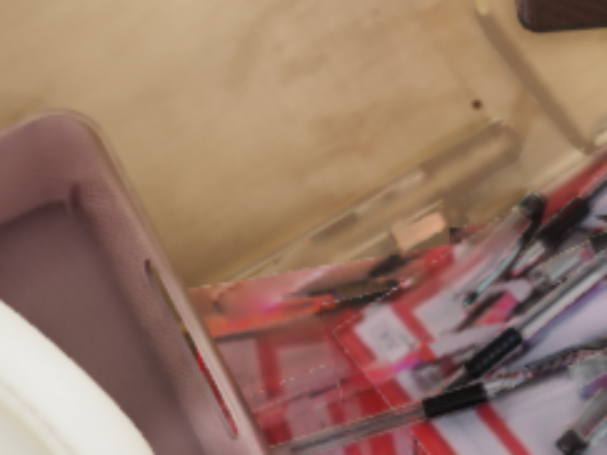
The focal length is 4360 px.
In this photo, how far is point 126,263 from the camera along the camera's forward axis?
1629mm

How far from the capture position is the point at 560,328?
1.701 m

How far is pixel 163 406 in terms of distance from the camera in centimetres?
163.1

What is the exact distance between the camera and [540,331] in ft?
5.579

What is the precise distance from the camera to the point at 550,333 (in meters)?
1.700

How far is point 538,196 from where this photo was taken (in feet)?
5.609

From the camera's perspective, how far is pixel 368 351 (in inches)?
66.90

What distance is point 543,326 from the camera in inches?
66.98

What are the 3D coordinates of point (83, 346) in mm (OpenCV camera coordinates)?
(-82, 44, 1641)

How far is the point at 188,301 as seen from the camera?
1.575 metres
